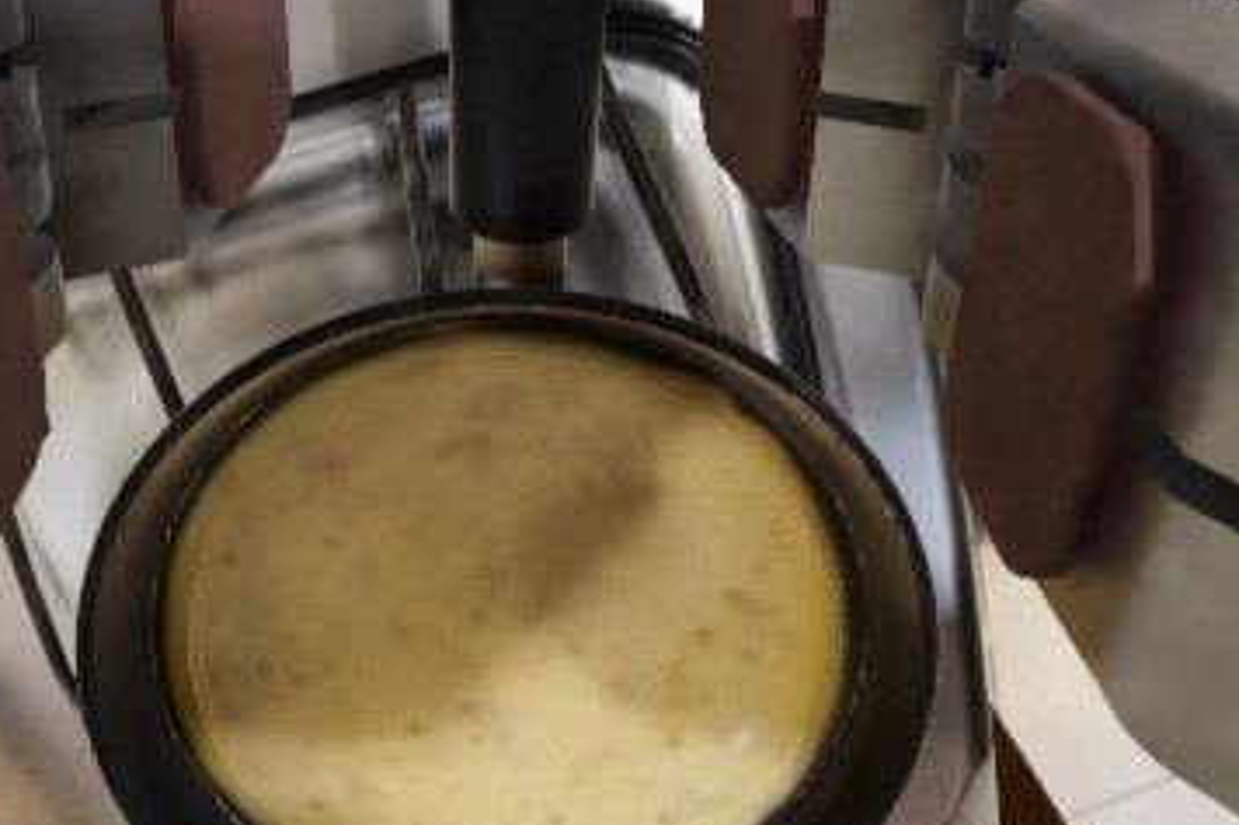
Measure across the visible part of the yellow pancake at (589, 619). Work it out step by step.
True size: about 12.3 cm
Opposite edges: (149, 619), (870, 619)
Size in pixels = 870 - 149 = 721 px
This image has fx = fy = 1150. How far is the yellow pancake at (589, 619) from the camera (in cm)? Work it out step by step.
Depth = focal length * true size / size in pixels = 1150 * 12.3 / 721 = 19.6 cm
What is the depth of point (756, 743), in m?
0.190
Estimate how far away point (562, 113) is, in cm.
13.3
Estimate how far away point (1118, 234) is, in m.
0.054
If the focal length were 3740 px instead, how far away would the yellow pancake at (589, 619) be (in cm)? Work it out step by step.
Depth = focal length * true size / size in pixels = 3740 * 12.3 / 721 = 63.8 cm
